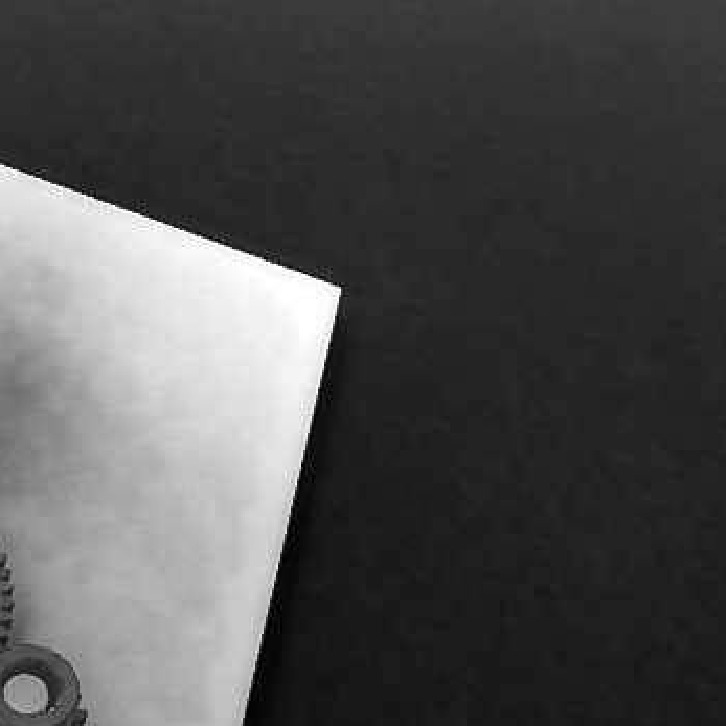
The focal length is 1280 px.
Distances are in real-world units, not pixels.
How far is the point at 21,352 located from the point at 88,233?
0.048 meters

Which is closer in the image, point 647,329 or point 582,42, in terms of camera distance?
point 647,329

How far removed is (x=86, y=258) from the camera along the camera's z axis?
1.020 feet

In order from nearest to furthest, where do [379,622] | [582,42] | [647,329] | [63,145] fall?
[379,622]
[63,145]
[647,329]
[582,42]

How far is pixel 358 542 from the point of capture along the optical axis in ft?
0.945

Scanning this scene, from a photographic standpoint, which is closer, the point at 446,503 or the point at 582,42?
the point at 446,503

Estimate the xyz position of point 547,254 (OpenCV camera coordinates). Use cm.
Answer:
(5.6, -3.3, 39.8)

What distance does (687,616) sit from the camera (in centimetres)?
30.8

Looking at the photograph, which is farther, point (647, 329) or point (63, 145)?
point (647, 329)

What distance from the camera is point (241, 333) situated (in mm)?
311

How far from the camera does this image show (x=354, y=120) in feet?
1.363

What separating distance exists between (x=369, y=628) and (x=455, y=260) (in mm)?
139

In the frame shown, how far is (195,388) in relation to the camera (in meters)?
0.293

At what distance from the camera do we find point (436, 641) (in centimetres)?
27.7

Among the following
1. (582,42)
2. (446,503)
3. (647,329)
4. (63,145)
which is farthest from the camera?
(582,42)

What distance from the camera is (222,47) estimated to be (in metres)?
0.420

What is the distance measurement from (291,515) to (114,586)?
5.2 cm

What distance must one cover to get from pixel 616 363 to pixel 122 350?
0.148 m

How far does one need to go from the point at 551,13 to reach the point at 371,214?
191mm

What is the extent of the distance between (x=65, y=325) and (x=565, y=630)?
132 mm

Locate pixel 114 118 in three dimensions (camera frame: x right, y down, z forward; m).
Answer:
(-0.073, -0.072, 0.370)

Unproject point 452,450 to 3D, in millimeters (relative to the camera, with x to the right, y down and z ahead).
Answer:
(22, 21, 320)

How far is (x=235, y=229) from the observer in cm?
35.3
